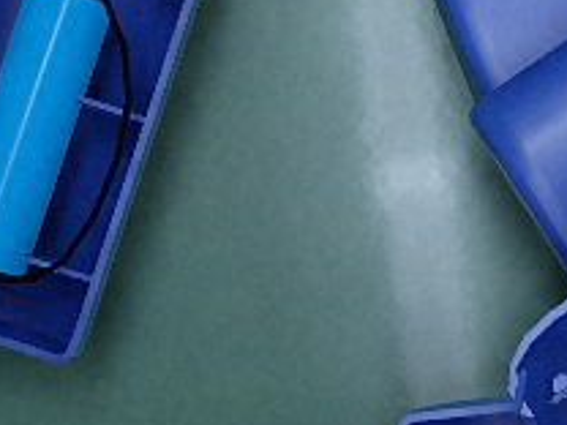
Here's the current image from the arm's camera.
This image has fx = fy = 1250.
The distance between the lens and the point at (143, 69) is 22.4 centimetres.
The estimated depth of the point at (557, 66) from the camera is 19.9 centimetres.
Measured from the camera, the point at (23, 53) is 21.1 centimetres away.
